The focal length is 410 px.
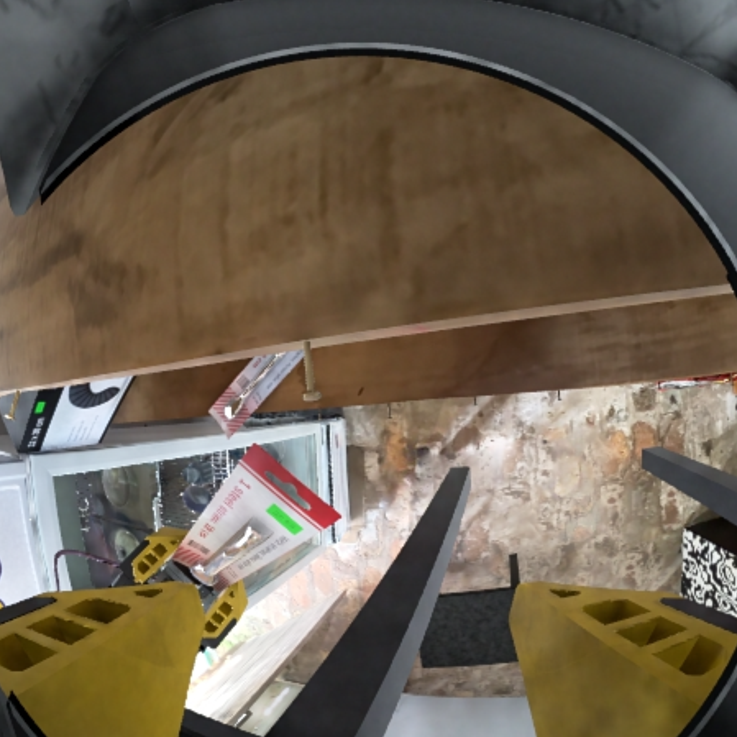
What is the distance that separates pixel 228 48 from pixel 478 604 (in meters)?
1.580

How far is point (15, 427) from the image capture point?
470 millimetres

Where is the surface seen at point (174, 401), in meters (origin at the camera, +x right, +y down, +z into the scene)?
(-0.308, 0.051, 0.597)

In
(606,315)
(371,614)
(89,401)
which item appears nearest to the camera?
(371,614)

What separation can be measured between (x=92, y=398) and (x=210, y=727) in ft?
1.933

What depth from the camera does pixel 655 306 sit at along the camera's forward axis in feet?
1.340

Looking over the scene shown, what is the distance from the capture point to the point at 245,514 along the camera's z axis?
0.711 ft

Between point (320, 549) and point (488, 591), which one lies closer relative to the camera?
point (488, 591)

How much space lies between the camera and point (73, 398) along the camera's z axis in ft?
1.695

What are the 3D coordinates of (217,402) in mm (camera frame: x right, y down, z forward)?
(-220, 50, 564)

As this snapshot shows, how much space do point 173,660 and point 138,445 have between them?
78.0 centimetres

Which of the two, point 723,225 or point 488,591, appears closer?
point 723,225

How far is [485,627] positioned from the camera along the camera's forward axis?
49.19 inches

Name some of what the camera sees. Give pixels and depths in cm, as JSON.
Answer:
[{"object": "metal straw", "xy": [235, 406], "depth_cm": 54.9}]

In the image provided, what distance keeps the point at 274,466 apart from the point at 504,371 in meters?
0.349

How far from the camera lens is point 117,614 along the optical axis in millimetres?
62

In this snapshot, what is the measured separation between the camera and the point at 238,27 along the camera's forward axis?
0.043 ft

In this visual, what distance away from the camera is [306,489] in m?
0.183
